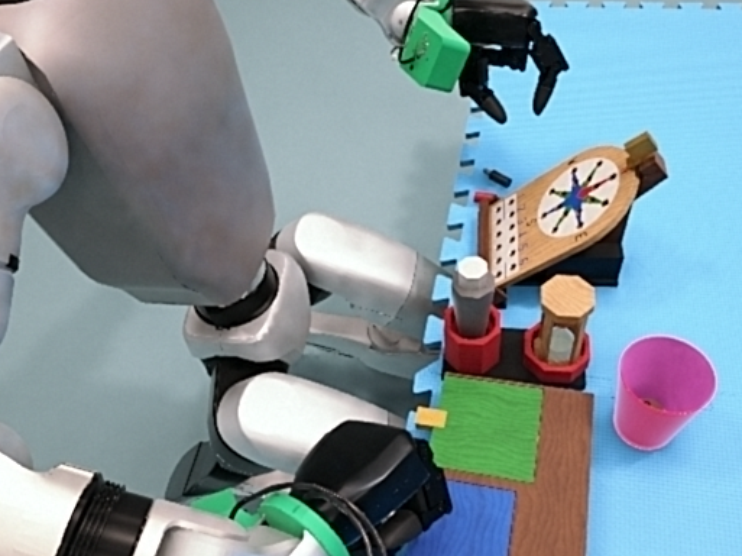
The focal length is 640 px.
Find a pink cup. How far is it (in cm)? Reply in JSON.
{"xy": [693, 375], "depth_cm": 53.1}
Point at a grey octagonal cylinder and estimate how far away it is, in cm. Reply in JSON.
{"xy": [475, 281], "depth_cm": 52.5}
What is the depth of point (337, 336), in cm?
92.7
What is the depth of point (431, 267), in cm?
82.1
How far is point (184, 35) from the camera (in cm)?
44.4
